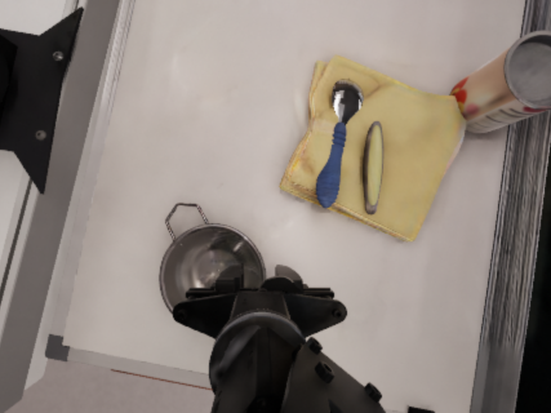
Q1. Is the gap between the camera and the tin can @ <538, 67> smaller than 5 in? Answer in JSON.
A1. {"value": false}

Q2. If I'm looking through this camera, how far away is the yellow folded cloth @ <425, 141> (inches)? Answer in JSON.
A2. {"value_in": 9.2}

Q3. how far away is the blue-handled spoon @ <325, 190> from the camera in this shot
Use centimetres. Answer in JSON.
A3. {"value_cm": 20.6}

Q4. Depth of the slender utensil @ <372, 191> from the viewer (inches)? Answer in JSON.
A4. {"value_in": 8.6}

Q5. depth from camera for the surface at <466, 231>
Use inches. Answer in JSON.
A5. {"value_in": 9.6}

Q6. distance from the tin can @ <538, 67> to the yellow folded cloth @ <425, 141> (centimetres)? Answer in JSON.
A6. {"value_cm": 9.4}

